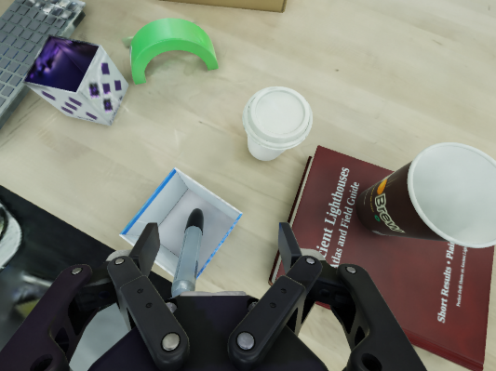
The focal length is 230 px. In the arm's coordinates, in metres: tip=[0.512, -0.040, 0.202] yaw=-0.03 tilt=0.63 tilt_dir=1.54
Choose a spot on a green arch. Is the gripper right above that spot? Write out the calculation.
Green arch: pixel (150, 37)
Spot straight below the gripper: (223, 232)
Gap right in the image ~ -0.104 m
Gap up in the image ~ 0.270 m
Image right, in the arm's axes = (cos(yaw), sin(yaw)) = (cos(-0.03), sin(-0.03)) = (1.000, -0.030)
Image up, in the arm's axes = (-sin(yaw), cos(yaw)) = (0.030, 1.000)
Move = gap right * image right + gap up * image up = -0.104 * (1.000, -0.030) + 0.270 * (0.030, 1.000) = (-0.096, 0.273) m
New position = tip + move = (0.512, -0.040) + (-0.096, 0.273) = (0.416, 0.233) m
Length of the move = sqrt((-0.096)**2 + 0.273**2) = 0.289 m
Lined up (within 0.02 m)? 0.289 >= 0.02, so no
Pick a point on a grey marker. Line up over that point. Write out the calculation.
Grey marker: pixel (188, 254)
Spot straight below the gripper: (223, 232)
Gap right in the image ~ -0.034 m
Gap up in the image ~ -0.025 m
Image right, in the arm's axes = (cos(yaw), sin(yaw)) = (cos(-0.03), sin(-0.03)) = (1.000, -0.030)
Image up, in the arm's axes = (-sin(yaw), cos(yaw)) = (0.030, 1.000)
Move = gap right * image right + gap up * image up = -0.034 * (1.000, -0.030) + (-0.025) * (0.030, 1.000) = (-0.035, -0.024) m
New position = tip + move = (0.512, -0.040) + (-0.035, -0.024) = (0.477, -0.064) m
Length of the move = sqrt((-0.035)**2 + (-0.024)**2) = 0.042 m
Lined up already (within 0.02 m)? 0.042 >= 0.02, so no
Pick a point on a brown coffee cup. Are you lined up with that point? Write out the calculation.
Brown coffee cup: pixel (438, 190)
Spot straight below the gripper: (223, 232)
Gap right in the image ~ 0.233 m
Gap up in the image ~ 0.040 m
Image right, in the arm's axes = (cos(yaw), sin(yaw)) = (cos(-0.03), sin(-0.03)) = (1.000, -0.030)
Image up, in the arm's axes = (-sin(yaw), cos(yaw)) = (0.030, 1.000)
Move = gap right * image right + gap up * image up = 0.233 * (1.000, -0.030) + 0.040 * (0.030, 1.000) = (0.234, 0.033) m
New position = tip + move = (0.512, -0.040) + (0.234, 0.033) = (0.746, -0.007) m
Length of the move = sqrt(0.234**2 + 0.033**2) = 0.236 m
Lined up (within 0.02 m)? 0.236 >= 0.02, so no
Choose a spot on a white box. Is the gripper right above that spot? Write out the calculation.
White box: pixel (61, 76)
Spot straight below the gripper: (223, 232)
Gap right in the image ~ -0.245 m
Gap up in the image ~ 0.230 m
Image right, in the arm's axes = (cos(yaw), sin(yaw)) = (cos(-0.03), sin(-0.03)) = (1.000, -0.030)
Image up, in the arm's axes = (-sin(yaw), cos(yaw)) = (0.030, 1.000)
Move = gap right * image right + gap up * image up = -0.245 * (1.000, -0.030) + 0.230 * (0.030, 1.000) = (-0.238, 0.237) m
New position = tip + move = (0.512, -0.040) + (-0.238, 0.237) = (0.274, 0.197) m
Length of the move = sqrt((-0.238)**2 + 0.237**2) = 0.336 m
Lined up (within 0.02 m)? 0.336 >= 0.02, so no
